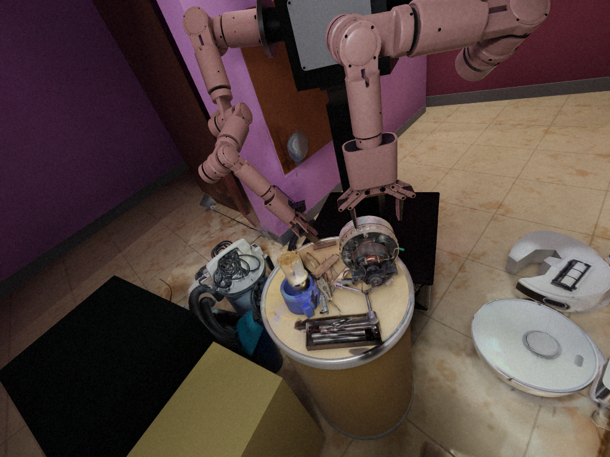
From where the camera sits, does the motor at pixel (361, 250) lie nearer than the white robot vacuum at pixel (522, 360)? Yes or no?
yes
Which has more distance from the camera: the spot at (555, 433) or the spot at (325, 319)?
The spot at (555, 433) is deeper.
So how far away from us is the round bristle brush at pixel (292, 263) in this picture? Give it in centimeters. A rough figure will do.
The round bristle brush at pixel (292, 263) sits about 62cm away.
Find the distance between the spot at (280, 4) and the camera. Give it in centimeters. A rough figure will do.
I'd say 73cm.
